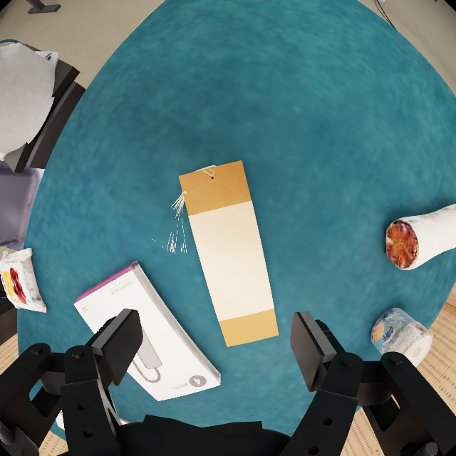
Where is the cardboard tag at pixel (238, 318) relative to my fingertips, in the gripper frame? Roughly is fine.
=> The fingertips will meet the cardboard tag at pixel (238, 318) after a gripper-frame move of 2 cm right, 8 cm down and 13 cm forward.
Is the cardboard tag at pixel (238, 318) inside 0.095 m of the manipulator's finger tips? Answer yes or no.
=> no
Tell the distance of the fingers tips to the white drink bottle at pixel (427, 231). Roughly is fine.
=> Close to 25 cm.
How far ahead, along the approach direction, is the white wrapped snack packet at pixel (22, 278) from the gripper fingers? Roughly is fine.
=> Roughly 10 cm.
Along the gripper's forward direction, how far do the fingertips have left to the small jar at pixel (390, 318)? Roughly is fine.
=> The small jar at pixel (390, 318) is 11 cm ahead.
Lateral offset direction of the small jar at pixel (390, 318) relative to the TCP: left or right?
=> Right.
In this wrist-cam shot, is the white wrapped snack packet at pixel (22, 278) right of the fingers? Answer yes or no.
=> no
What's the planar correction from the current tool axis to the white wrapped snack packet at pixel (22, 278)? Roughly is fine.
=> The in-plane displacement from the gripper axis to the white wrapped snack packet at pixel (22, 278) amounts to 29 cm left and 4 cm down.
